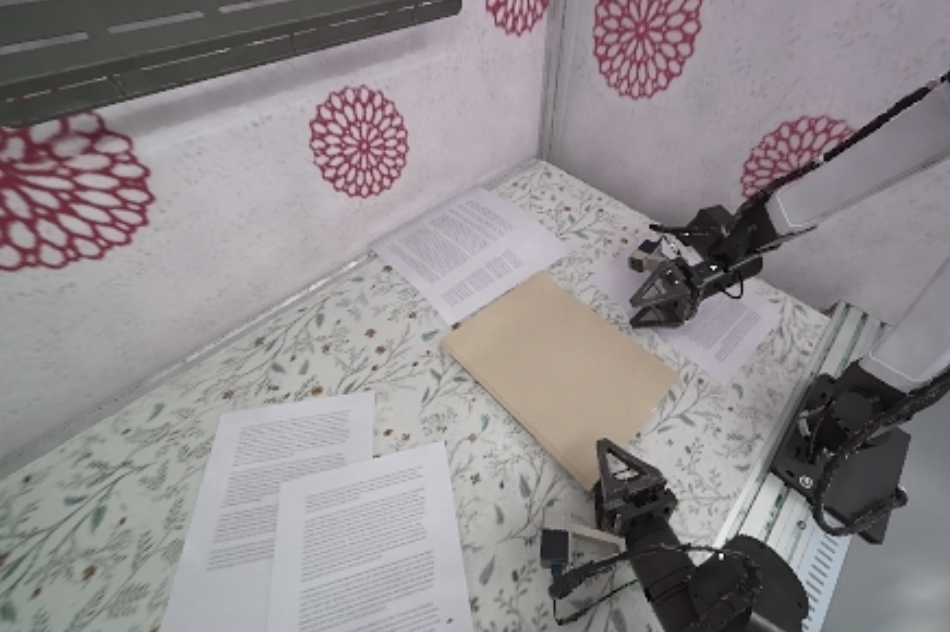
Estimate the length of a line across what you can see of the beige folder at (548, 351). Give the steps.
Actual size ≈ 30.9 cm
Endpoints: (496, 301), (634, 433)
Size in the image = √((634 − 496)² + (433 − 301)²) = 191 px
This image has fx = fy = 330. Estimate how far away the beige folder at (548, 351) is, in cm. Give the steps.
Depth = focal length × actual size / size in the image = 330 × 30.9 / 191 = 53.4 cm
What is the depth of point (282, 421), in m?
0.471
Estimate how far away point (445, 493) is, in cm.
43.0
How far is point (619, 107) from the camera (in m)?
0.697
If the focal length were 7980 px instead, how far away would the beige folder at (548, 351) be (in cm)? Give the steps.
Depth = focal length × actual size / size in the image = 7980 × 30.9 / 191 = 1291.0 cm
